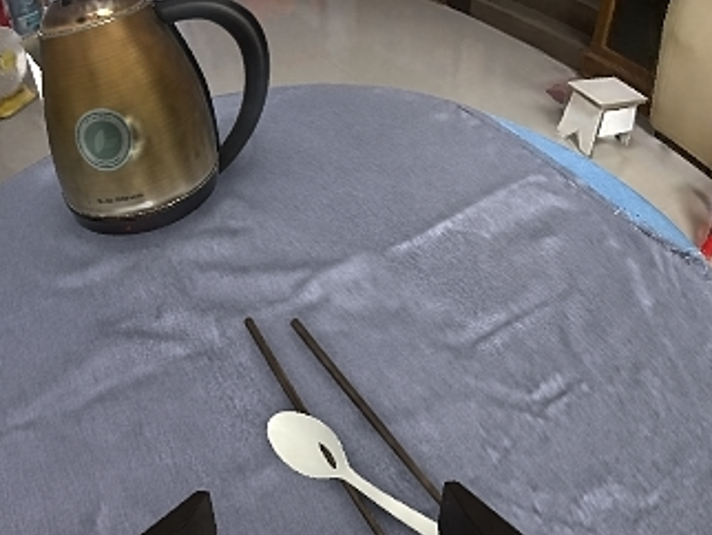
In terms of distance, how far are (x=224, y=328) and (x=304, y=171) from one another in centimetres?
20.6

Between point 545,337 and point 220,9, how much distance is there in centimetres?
36.7

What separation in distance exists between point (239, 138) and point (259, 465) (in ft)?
1.026

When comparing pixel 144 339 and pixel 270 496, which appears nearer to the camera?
pixel 270 496

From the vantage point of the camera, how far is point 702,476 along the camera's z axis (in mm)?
278

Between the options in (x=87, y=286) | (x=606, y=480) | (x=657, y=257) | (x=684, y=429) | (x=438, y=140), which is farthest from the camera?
(x=438, y=140)

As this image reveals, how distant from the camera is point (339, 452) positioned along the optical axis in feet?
0.940

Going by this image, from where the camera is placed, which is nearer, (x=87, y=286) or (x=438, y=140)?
(x=87, y=286)

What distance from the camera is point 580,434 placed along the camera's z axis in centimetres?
30.6

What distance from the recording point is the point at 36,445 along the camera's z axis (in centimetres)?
28.6

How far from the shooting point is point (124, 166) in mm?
387

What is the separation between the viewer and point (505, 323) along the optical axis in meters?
0.372

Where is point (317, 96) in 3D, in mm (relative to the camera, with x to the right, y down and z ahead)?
(-48, -221, 628)

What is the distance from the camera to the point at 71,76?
1.108ft

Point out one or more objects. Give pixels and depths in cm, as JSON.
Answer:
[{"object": "white spoon", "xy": [292, 425], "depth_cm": 29.8}, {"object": "gold electric kettle", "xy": [169, 153], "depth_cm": 39.9}, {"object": "dark brown chopstick", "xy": [436, 496], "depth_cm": 27.2}]

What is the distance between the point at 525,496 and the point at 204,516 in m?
0.243

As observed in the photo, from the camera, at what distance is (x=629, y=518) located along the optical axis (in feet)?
0.859

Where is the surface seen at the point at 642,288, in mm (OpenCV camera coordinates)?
(255, 14, 403)
